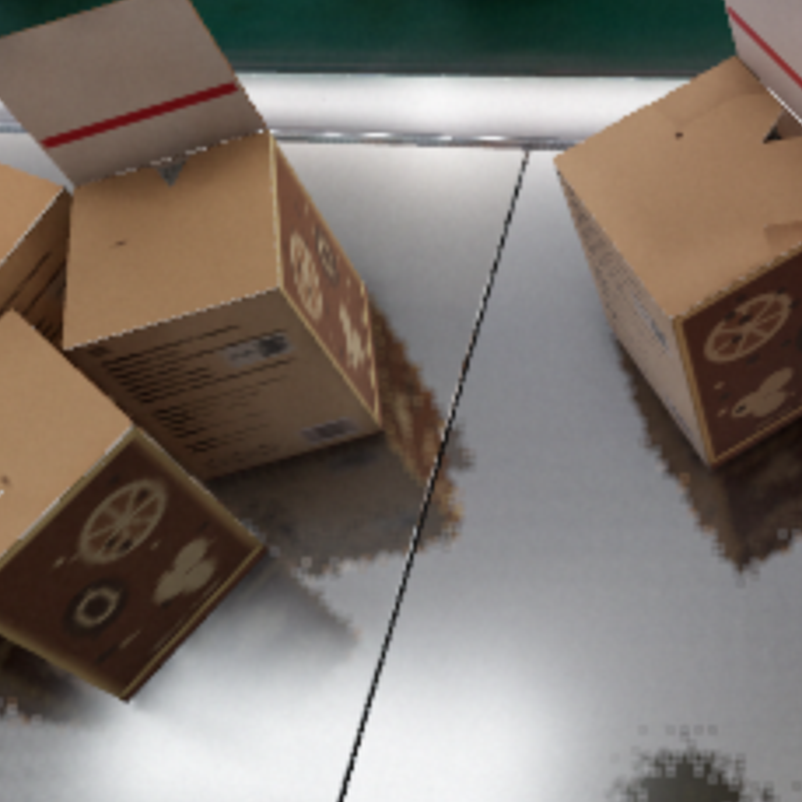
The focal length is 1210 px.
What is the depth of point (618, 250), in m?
0.359
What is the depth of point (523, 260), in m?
0.495
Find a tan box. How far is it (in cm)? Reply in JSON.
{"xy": [260, 281], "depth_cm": 38.3}
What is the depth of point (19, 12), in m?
0.671
